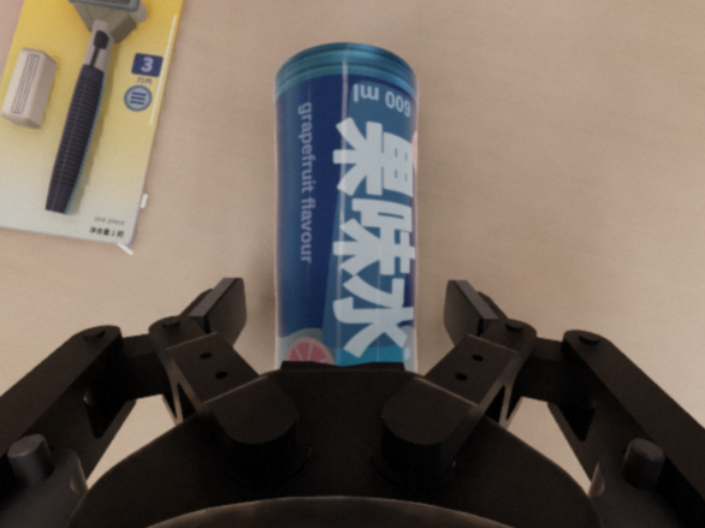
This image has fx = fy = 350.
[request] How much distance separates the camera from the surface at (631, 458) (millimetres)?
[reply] It's roughly 63 millimeters from the lens.
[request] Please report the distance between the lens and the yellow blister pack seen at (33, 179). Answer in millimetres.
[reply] Estimated at 191 millimeters.
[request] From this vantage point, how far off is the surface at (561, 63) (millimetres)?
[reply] Its depth is about 205 millimeters.
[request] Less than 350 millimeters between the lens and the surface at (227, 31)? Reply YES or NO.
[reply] YES
